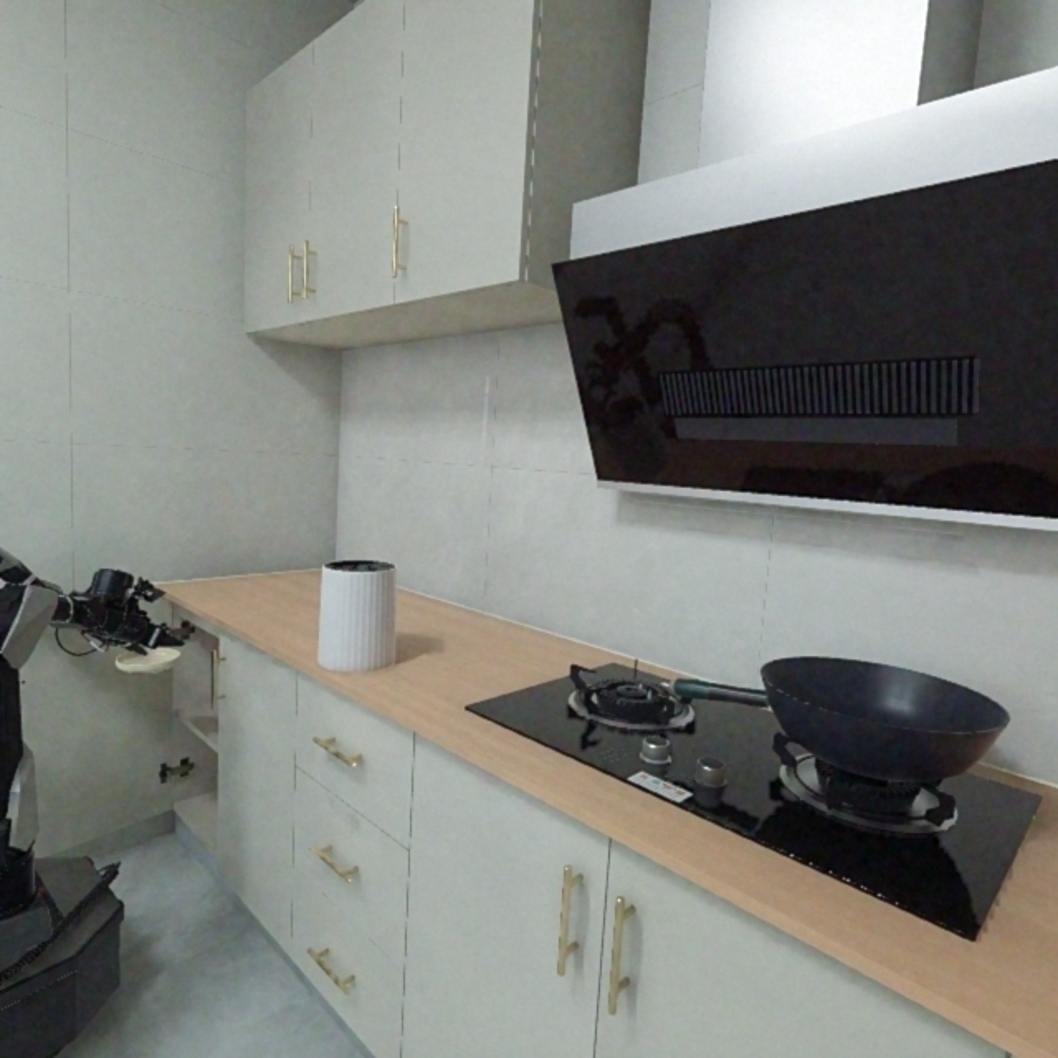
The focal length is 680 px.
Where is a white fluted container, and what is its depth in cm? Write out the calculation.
Position in the image: (369, 617)
Edges: (321, 614), (396, 617)
Size in the image = √((396 - 321)² + (617 - 614)²) = 75 px
Real size ≈ 14.5 cm
Distance from the camera = focal length · real size / size in the image = 680 · 14.5 / 75 = 131.5 cm
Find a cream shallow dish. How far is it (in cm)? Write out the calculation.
Position in the image: (141, 667)
Edges: (115, 661), (178, 661)
Size in the image = 178 - 115 = 63 px
Real size ≈ 15.2 cm
Distance from the camera = focal length · real size / size in the image = 680 · 15.2 / 63 = 164.1 cm
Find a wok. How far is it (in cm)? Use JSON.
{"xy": [919, 726], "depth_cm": 97.8}
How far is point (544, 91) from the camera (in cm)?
124.7
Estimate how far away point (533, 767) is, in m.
0.954
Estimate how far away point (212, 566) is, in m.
2.098
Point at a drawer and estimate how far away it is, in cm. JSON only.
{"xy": [333, 825], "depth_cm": 132.8}
